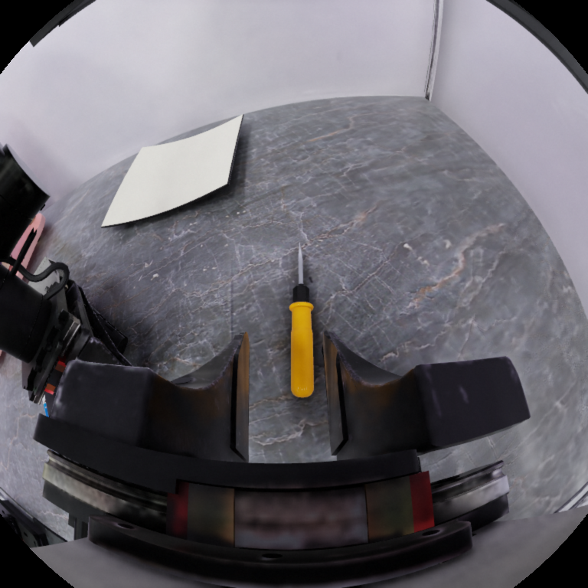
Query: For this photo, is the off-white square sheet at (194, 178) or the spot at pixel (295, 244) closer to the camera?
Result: The spot at pixel (295, 244) is closer.
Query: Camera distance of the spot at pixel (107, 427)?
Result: 25 mm or so.
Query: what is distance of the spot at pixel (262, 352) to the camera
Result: It's 202 mm away.
